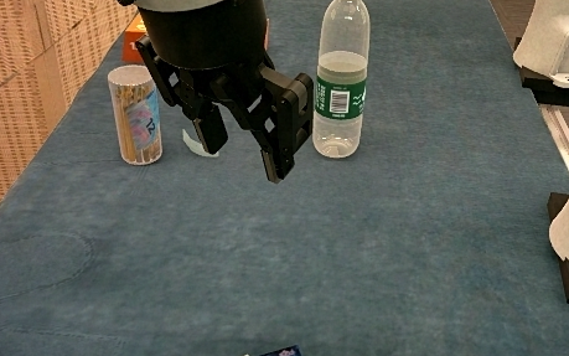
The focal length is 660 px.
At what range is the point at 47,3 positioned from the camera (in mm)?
1651

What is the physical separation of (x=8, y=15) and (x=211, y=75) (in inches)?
54.57

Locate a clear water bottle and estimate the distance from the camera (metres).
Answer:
[347, 24], 0.771 metres

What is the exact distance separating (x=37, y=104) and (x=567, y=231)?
1.460 m

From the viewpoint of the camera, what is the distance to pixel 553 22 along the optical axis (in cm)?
103.5

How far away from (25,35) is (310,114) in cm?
142.7

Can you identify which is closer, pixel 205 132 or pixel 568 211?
pixel 205 132

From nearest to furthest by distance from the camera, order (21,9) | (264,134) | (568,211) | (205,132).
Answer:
1. (264,134)
2. (205,132)
3. (568,211)
4. (21,9)

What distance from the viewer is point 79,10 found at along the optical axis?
174.5 centimetres

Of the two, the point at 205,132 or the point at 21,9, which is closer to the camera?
the point at 205,132

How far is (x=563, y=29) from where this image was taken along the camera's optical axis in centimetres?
102.3

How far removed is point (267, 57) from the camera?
0.415 m

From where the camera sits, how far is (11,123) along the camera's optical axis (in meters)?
1.795

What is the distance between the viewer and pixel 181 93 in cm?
46.6

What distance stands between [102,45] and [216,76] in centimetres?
152.9

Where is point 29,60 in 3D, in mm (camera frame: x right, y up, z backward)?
(-648, 300, -1698)

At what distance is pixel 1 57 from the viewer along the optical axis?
168.8 cm

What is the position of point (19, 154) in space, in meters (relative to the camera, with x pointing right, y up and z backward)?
(-0.735, 0.065, -1.852)
